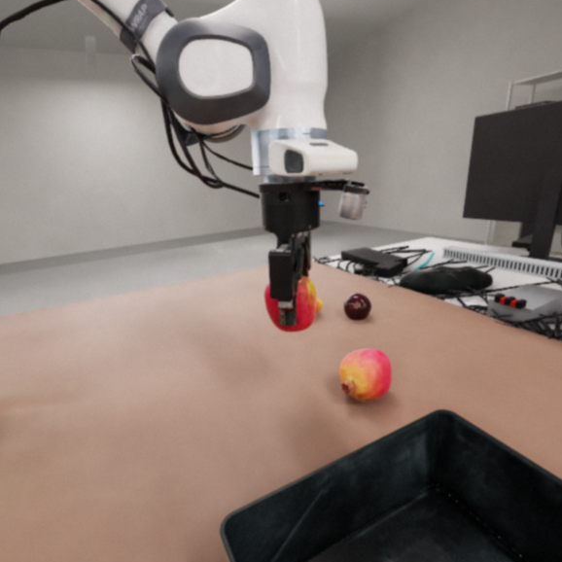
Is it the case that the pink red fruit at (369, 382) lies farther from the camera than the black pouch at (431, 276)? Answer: Nope
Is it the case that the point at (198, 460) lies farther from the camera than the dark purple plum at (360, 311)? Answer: Nope
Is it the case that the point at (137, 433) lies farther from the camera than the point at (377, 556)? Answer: Yep
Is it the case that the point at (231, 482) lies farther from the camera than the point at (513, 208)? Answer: Nope
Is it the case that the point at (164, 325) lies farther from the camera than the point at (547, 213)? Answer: Nope
